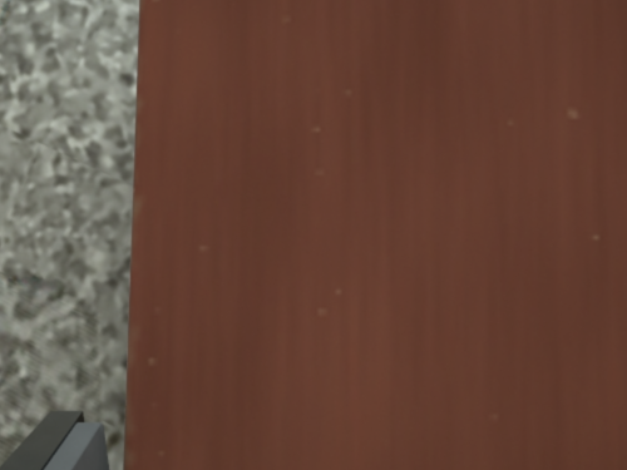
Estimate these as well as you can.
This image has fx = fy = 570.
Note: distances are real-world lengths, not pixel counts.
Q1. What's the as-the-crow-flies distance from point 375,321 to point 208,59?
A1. 4.0 cm.

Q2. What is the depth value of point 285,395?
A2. 7.2 cm.

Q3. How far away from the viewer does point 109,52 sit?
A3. 14.8 cm.

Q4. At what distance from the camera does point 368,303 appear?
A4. 7.1 cm.

